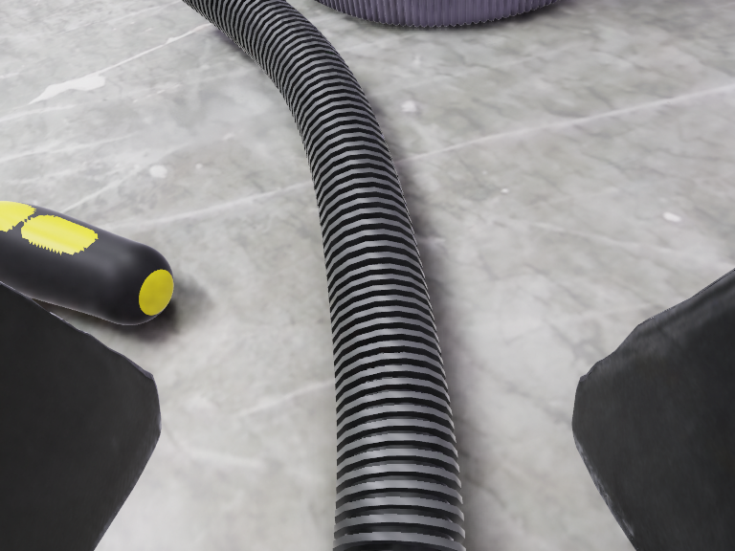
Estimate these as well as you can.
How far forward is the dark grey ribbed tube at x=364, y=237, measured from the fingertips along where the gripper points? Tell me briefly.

Around 5.6 cm to go.

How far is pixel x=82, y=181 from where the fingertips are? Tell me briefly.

The gap is 16.8 cm.

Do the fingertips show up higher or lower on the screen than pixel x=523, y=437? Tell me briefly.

In the image, the fingertips appear higher than pixel x=523, y=437.

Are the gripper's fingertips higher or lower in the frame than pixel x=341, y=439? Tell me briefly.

In the frame, the gripper's fingertips appear higher than pixel x=341, y=439.

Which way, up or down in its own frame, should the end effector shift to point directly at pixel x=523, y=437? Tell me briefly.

The gripper should go down.

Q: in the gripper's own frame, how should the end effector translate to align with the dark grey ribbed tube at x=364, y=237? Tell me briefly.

0.1 cm left and 0.4 cm up should do it.

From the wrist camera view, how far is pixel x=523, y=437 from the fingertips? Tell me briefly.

My estimate: 6.0 cm.

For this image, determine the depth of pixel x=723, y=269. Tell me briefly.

Close to 15.2 cm.

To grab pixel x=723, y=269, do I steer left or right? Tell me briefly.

From what I can see, right.

